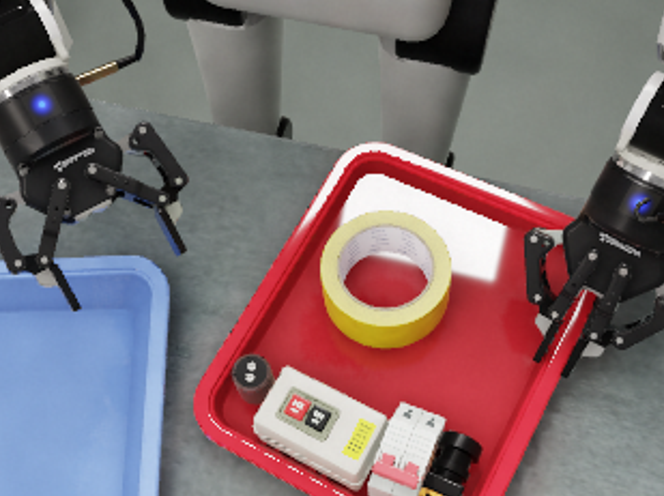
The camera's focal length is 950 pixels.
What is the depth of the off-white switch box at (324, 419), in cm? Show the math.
Actual size ≈ 6.2 cm
Edges: (302, 461), (339, 393)
Apparent size = √((339 - 302)² + (461 - 393)²) = 77 px
Depth = focal length × actual size / apparent size = 950 × 6.2 / 77 = 76.5 cm
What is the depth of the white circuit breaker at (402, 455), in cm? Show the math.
Actual size ≈ 3.9 cm
Edges: (380, 446), (429, 466)
Apparent size = √((429 - 380)² + (466 - 446)²) = 53 px
Depth = focal length × actual size / apparent size = 950 × 3.9 / 53 = 69.9 cm
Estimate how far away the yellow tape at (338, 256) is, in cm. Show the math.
Actual size ≈ 11.8 cm
Edges: (385, 210), (385, 347)
Apparent size = 347 - 210 = 137 px
Depth = focal length × actual size / apparent size = 950 × 11.8 / 137 = 81.8 cm
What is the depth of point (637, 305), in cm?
81.8
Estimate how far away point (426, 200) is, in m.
0.887
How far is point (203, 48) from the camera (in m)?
1.110
